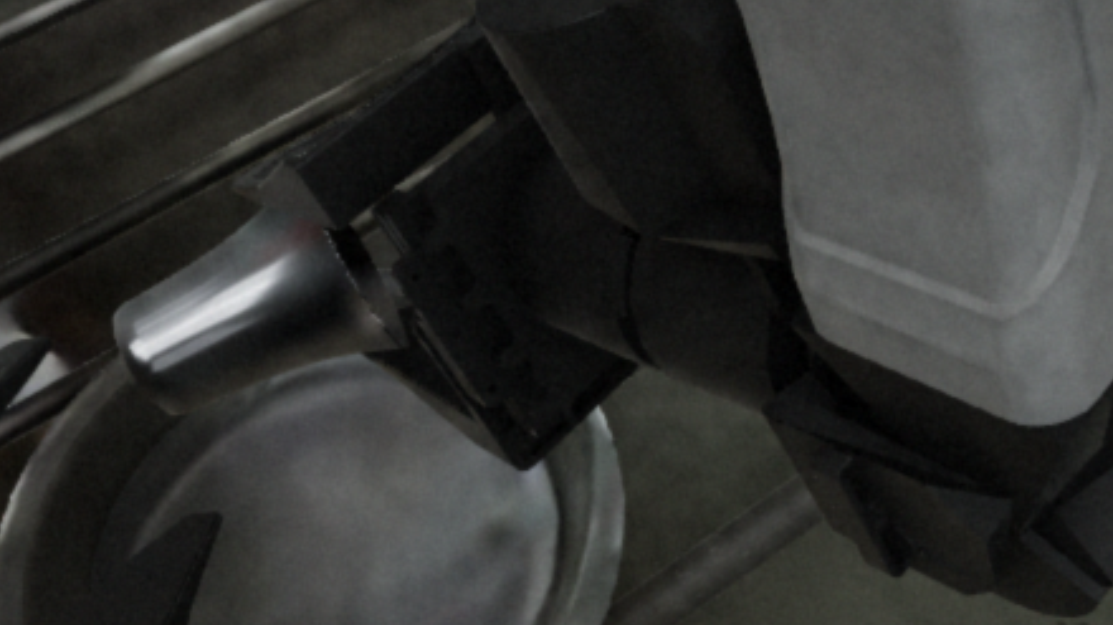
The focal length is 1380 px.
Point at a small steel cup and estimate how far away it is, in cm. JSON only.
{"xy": [180, 342], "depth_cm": 39.0}
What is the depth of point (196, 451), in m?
0.650
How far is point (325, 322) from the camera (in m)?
0.393
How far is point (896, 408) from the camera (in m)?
0.235
